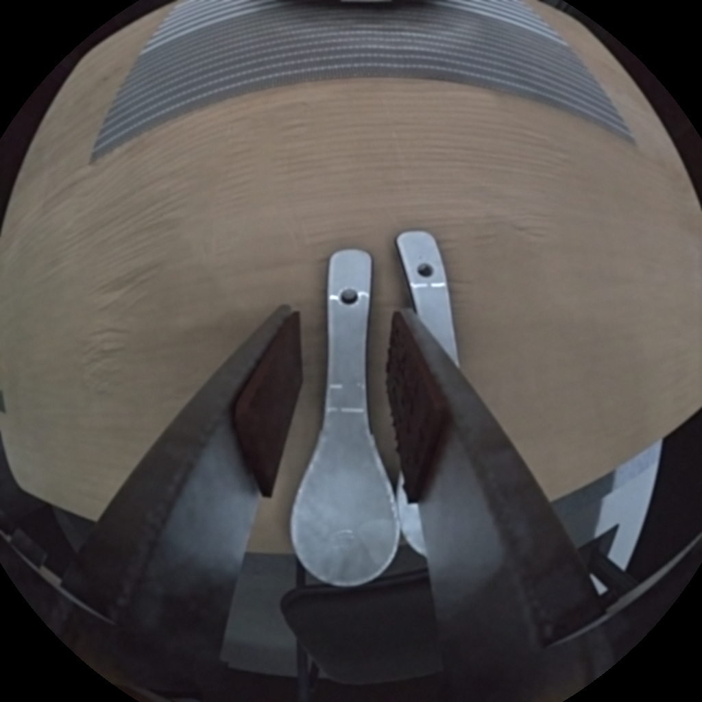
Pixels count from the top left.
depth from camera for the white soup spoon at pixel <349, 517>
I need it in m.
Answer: 0.108 metres
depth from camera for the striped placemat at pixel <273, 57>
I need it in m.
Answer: 0.105 metres
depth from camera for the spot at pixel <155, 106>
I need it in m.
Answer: 0.105 metres
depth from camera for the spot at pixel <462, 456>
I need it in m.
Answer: 0.032 metres
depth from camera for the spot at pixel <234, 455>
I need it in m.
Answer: 0.040 metres
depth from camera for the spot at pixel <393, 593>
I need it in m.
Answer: 0.293 metres
